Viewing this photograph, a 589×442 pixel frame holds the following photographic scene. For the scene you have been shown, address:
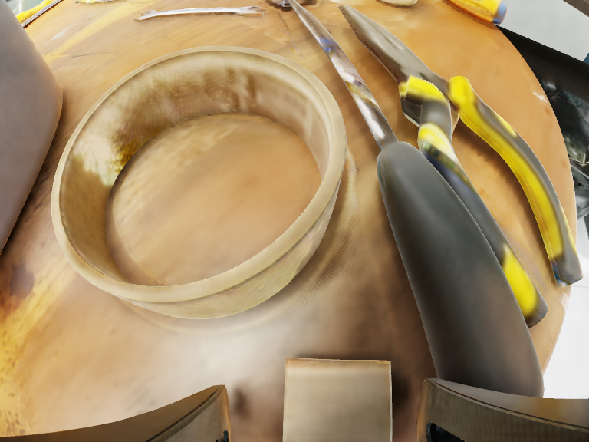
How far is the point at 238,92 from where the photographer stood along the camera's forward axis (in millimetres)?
105

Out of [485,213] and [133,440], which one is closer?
[133,440]

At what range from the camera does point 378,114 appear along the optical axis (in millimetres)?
94

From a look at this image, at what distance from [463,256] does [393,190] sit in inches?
1.08

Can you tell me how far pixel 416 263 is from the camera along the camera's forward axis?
0.237ft

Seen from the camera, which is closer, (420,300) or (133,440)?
(133,440)

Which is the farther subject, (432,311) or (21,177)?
(21,177)

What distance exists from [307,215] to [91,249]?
0.212ft

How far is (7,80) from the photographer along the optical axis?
0.071m

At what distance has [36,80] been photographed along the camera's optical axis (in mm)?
92

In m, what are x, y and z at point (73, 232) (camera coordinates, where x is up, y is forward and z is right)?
(-0.003, 0.068, -0.062)

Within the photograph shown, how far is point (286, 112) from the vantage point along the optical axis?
104 millimetres

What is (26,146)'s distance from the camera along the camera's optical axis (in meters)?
0.089

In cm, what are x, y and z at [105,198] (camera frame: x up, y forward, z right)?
(0.8, 9.7, -7.1)

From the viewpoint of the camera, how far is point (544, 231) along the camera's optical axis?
8.6 cm

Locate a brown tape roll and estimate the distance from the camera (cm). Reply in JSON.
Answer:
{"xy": [113, 130], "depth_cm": 9.3}

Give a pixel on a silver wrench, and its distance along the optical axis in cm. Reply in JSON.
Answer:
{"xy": [147, 16], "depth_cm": 15.9}

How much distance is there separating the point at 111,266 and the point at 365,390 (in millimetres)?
80

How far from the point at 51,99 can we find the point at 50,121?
0.54 inches

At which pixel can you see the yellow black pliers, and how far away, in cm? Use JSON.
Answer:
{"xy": [426, 96], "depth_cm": 9.6}
